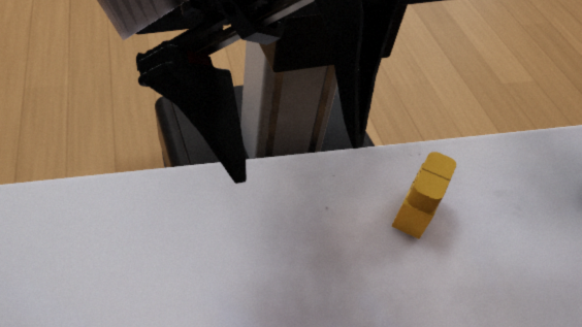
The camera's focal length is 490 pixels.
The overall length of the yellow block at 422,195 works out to 8cm.
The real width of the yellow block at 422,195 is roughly 3cm.
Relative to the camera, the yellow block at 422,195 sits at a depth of 43cm.
